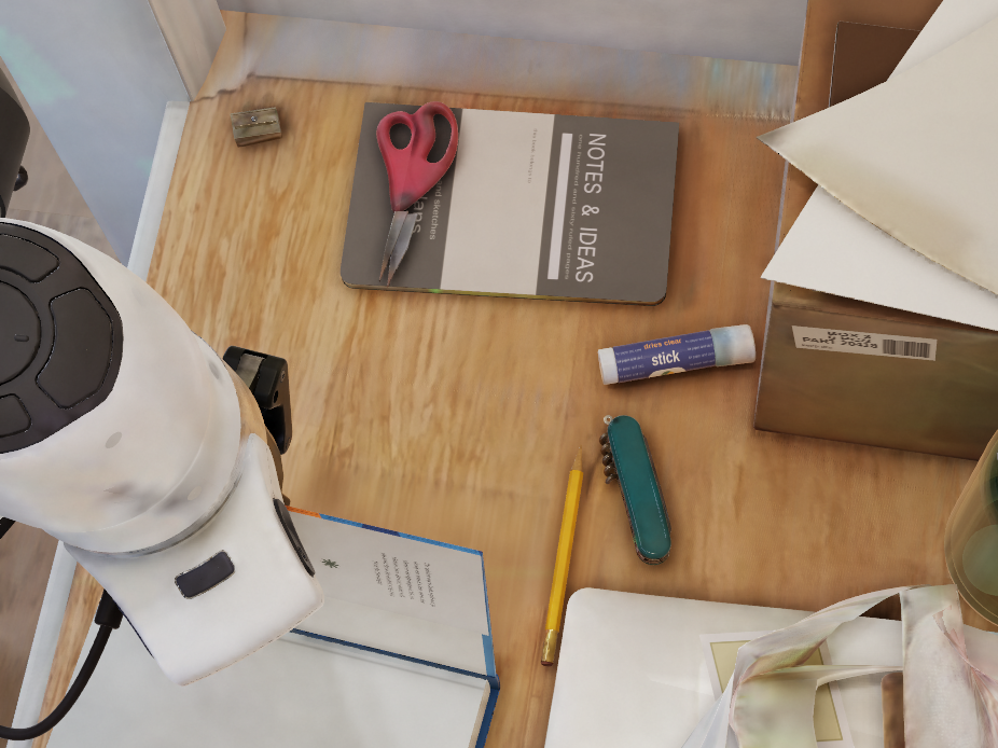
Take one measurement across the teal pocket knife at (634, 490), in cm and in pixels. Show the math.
True size ≈ 9.3 cm
Edge pixels: (613, 417), (656, 564)
Size in the image = sqrt((656 - 613)^2 + (564 - 417)^2) = 153 px
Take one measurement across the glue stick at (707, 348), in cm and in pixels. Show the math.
True size ≈ 6.4 cm
Edge pixels: (647, 357), (754, 342)
Size in the image = sqrt((754 - 647)^2 + (357 - 342)^2) = 108 px
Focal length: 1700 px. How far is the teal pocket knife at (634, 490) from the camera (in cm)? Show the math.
Depth = focal length * true size / size in the image = 1700 * 9.3 / 153 = 103.3 cm
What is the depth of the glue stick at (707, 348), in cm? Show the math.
Depth = focal length * true size / size in the image = 1700 * 6.4 / 108 = 100.7 cm
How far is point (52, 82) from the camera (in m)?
1.149
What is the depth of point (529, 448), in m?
1.020
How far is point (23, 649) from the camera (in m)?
1.752
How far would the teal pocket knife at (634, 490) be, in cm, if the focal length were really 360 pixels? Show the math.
Depth = focal length * true size / size in the image = 360 * 9.3 / 153 = 21.9 cm
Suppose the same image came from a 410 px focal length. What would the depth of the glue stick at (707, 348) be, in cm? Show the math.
Depth = focal length * true size / size in the image = 410 * 6.4 / 108 = 24.3 cm
